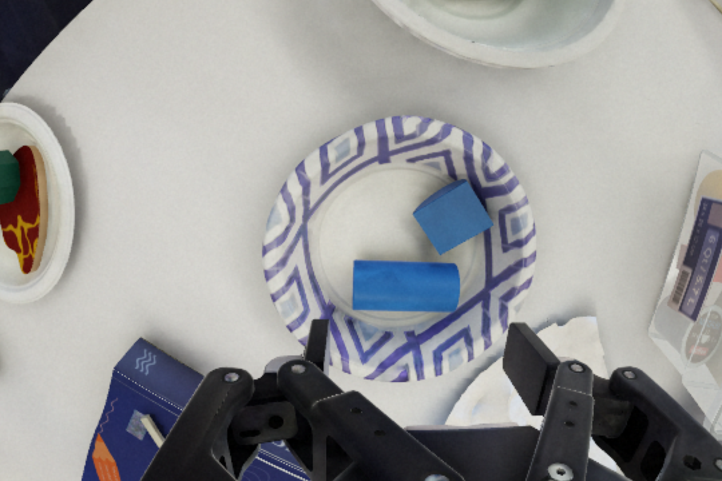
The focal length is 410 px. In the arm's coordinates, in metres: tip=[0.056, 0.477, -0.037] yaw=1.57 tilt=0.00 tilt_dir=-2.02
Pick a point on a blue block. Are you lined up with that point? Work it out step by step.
Blue block: at (440, 279)
Spot straight below the gripper: (402, 284)
Error right in the picture ≈ 0.022 m
Error up in the picture ≈ 0.003 m
Picture right, in the arm's axes = (cos(yaw), sin(yaw)) = (cos(1.57), sin(1.57)) = (0.001, 1.000)
Picture up, in the arm's axes = (-sin(yaw), cos(yaw)) = (-1.000, 0.001)
Move = error right × picture right + error up × picture up = 0.022 × (0.001, 1.000) + 0.003 × (-1.000, 0.001) = (-0.003, 0.022) m
Target = tip + move = (0.056, 0.477) + (-0.003, 0.022) = (0.053, 0.499) m
Distance to move = √((-0.003)² + 0.022²) = 0.022 m
Lined up (within 0.02 m)? 0.022 ≥ 0.02, so no
